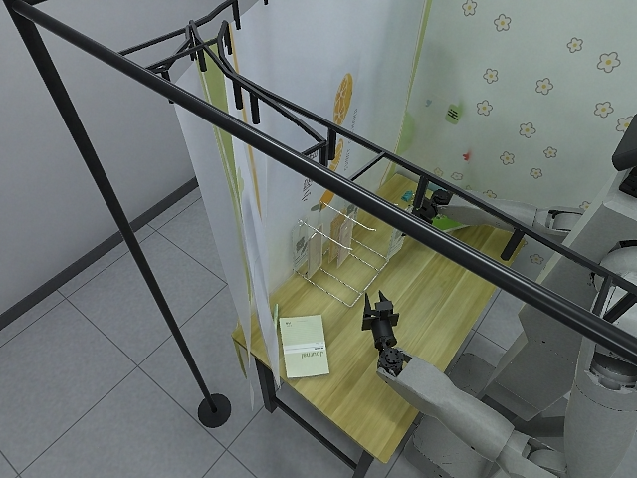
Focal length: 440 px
Let me know the depth of pixel x=509, y=389. Answer: Close to 1.34 metres.
Please tell me whether pixel x=119, y=296 or the pale green notebook at x=296, y=340 is farther from the camera. Answer: That would be pixel x=119, y=296.
What is the distance between the camera and pixel x=92, y=14? Answer: Roughly 1.83 metres from the viewpoint.
